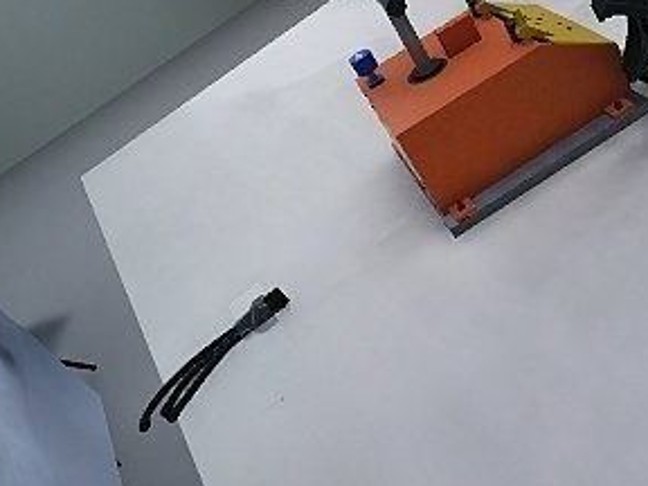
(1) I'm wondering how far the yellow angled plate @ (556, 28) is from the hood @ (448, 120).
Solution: ~0.146 m.
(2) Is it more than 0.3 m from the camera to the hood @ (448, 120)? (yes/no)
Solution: Yes.
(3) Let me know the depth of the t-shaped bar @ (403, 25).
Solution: ~0.641 m.
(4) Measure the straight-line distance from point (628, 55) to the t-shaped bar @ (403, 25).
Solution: ~0.200 m.
